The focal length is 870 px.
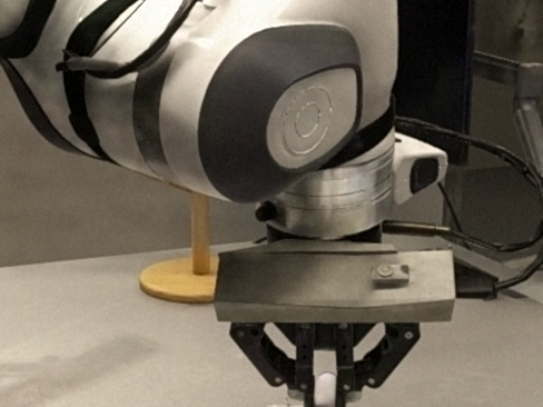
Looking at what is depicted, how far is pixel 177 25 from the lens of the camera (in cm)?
40.0

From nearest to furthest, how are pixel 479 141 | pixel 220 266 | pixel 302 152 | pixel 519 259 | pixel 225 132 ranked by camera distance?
1. pixel 225 132
2. pixel 302 152
3. pixel 220 266
4. pixel 479 141
5. pixel 519 259

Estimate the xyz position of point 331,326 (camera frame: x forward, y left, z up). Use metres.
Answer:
(0.587, -0.041, -0.084)

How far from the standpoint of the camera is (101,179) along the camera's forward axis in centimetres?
181.5

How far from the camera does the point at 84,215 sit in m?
1.815

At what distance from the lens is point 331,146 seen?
445mm

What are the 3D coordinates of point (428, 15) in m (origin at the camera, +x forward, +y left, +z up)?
(1.129, -0.203, 0.242)

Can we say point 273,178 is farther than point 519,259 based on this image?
No

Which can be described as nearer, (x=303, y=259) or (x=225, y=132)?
(x=225, y=132)

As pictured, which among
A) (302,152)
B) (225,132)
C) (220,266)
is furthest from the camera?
(220,266)

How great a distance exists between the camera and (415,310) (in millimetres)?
471

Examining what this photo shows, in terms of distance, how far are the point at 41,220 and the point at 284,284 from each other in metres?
1.386

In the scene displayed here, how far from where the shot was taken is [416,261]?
484 millimetres

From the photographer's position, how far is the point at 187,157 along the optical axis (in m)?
0.414

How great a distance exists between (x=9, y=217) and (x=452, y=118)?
39.46 inches

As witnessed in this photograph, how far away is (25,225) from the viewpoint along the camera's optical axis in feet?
5.811

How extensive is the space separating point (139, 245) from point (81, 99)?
4.761ft

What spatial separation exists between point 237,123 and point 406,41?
817 mm

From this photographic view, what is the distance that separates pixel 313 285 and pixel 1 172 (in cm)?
137.5

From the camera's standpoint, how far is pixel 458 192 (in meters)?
2.138

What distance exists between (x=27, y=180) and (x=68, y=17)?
4.452ft

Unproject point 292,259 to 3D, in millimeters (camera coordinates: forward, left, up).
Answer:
(494, -12, -32)

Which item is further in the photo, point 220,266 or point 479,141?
point 479,141
